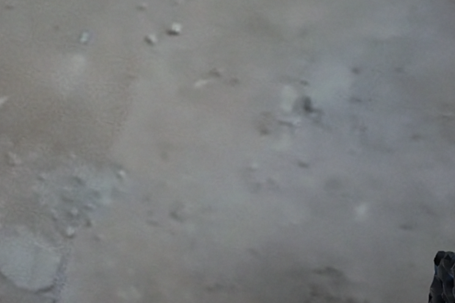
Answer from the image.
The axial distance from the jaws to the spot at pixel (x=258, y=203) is 21.4 centimeters.
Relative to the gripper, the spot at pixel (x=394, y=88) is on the right.
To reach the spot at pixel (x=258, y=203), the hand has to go right.
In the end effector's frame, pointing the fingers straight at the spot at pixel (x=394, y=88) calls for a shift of 13.1 centimeters right and 7.7 centimeters down.
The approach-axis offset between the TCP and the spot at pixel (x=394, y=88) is 24.6 centimeters.
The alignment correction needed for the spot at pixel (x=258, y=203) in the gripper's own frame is 3.9 centimeters right and 15.1 centimeters down.
